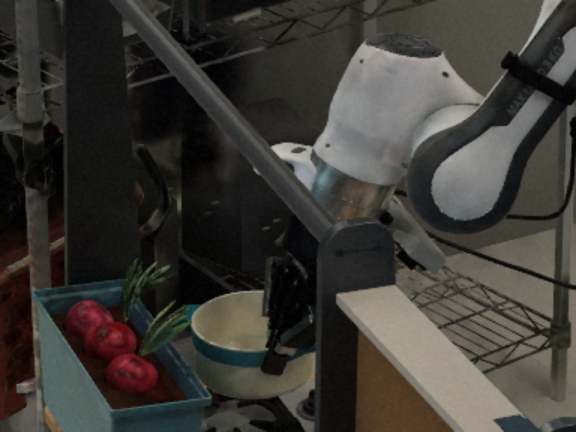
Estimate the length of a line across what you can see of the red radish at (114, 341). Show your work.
Physical size ≈ 5.0 cm
Endpoints: (84, 341), (136, 341)
Apparent size = 136 − 84 = 52 px
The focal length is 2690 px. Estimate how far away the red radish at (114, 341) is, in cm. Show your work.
Distance = focal length × physical size / apparent size = 2690 × 5.0 / 52 = 258.7 cm
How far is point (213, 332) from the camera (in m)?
2.693
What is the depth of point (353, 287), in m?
2.015
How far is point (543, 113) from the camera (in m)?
2.399
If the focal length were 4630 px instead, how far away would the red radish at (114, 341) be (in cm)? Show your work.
Distance = focal length × physical size / apparent size = 4630 × 5.0 / 52 = 445.2 cm
